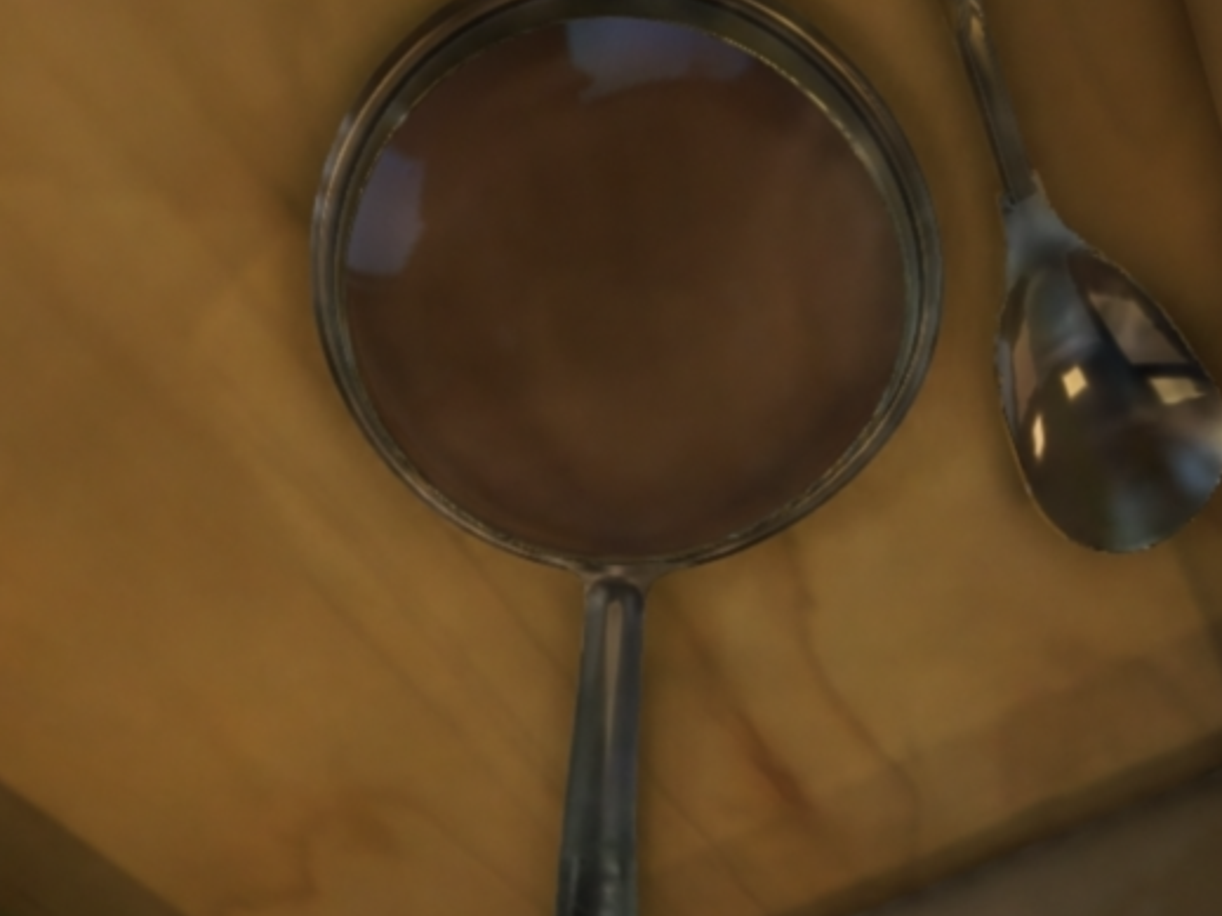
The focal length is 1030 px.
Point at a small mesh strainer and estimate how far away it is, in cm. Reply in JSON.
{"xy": [658, 304], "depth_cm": 11.2}
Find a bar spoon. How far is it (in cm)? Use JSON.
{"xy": [1063, 392], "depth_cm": 13.8}
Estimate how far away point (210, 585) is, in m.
0.15
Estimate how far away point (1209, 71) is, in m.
0.12
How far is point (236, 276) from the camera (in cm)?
13.0
